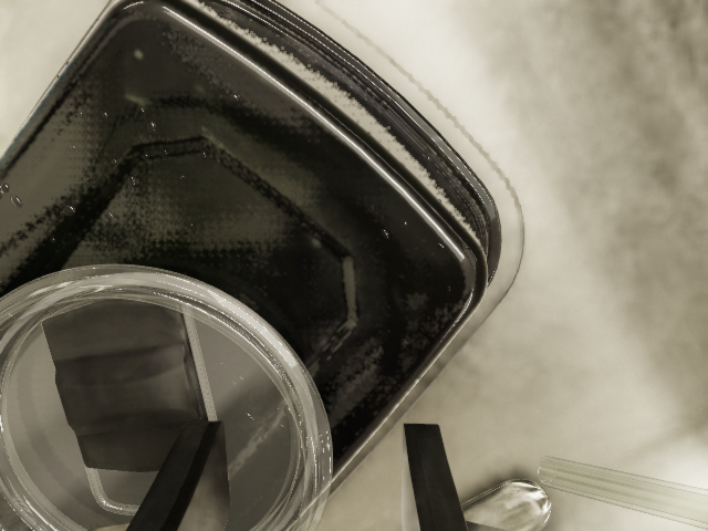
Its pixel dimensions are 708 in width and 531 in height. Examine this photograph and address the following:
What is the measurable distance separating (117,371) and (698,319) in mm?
179

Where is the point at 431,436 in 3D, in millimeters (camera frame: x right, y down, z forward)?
(14, 32, 100)

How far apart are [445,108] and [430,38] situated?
0.068 ft

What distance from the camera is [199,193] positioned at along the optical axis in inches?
4.90

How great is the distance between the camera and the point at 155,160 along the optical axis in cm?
12.3

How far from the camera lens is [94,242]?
0.13 meters

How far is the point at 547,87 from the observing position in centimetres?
16.2

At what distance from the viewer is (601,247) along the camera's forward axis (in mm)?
174

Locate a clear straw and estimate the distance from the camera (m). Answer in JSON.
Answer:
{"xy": [660, 498], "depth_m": 0.154}

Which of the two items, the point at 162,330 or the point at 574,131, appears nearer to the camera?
the point at 162,330

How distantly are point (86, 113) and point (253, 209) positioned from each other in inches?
1.63

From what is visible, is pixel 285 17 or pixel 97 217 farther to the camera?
pixel 285 17

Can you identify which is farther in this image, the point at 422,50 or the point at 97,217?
the point at 422,50

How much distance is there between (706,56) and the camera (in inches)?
6.00

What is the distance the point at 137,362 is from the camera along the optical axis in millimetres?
122

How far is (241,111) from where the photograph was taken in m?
0.12

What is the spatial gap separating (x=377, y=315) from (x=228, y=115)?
0.187 feet

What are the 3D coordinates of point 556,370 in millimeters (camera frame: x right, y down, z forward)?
(70, 36, 185)
